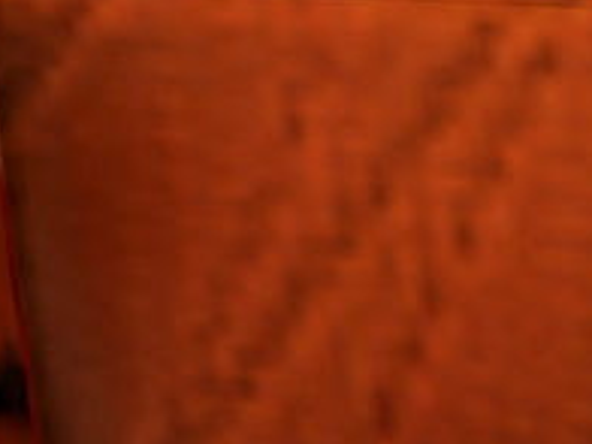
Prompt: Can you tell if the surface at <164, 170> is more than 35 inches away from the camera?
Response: No.

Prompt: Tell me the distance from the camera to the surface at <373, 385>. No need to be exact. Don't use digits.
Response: Twenty-two inches.

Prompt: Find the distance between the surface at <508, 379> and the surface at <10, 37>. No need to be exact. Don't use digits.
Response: Two inches.

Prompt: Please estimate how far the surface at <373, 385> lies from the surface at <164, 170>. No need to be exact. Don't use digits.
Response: One inch.

